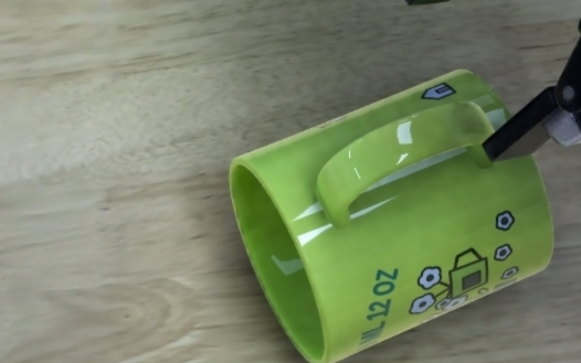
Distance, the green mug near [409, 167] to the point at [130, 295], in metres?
0.136m
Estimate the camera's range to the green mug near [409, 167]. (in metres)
0.744m
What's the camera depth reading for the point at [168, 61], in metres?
0.874m
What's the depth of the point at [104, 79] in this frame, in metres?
0.869m
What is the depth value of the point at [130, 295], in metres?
0.813m
